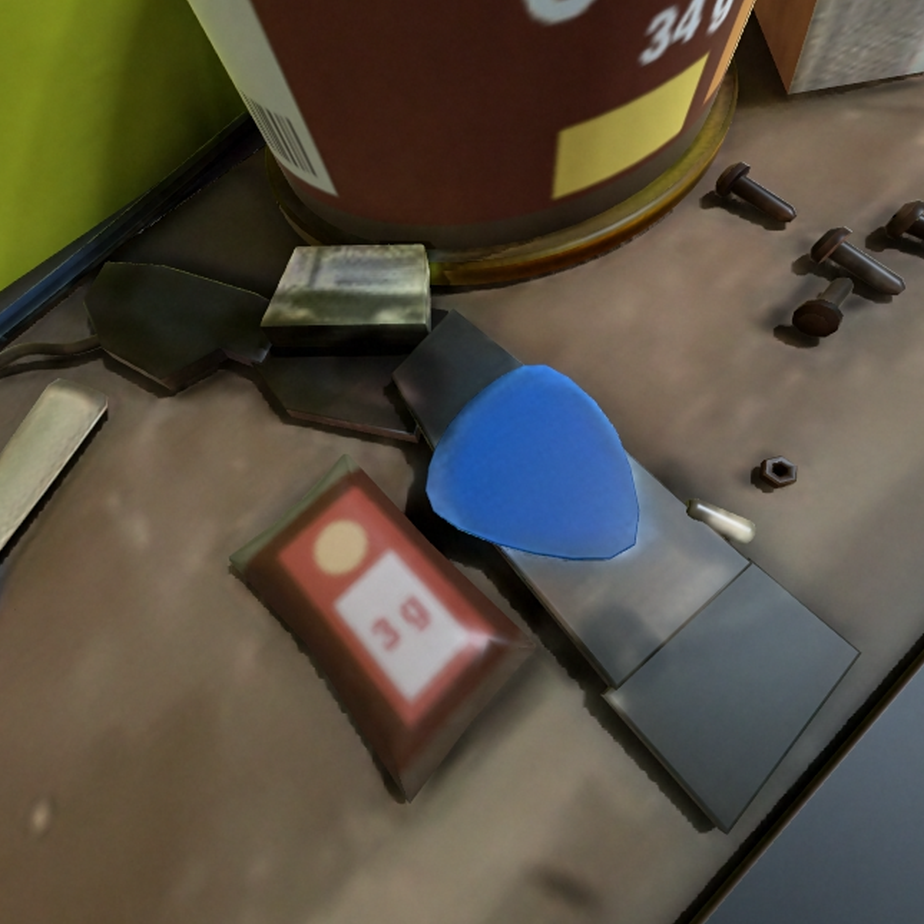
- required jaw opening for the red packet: 2.2 centimeters.
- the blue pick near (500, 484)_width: 2.7 centimeters.
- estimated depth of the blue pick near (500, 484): 7.5 centimeters.
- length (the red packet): 3.8 centimeters.
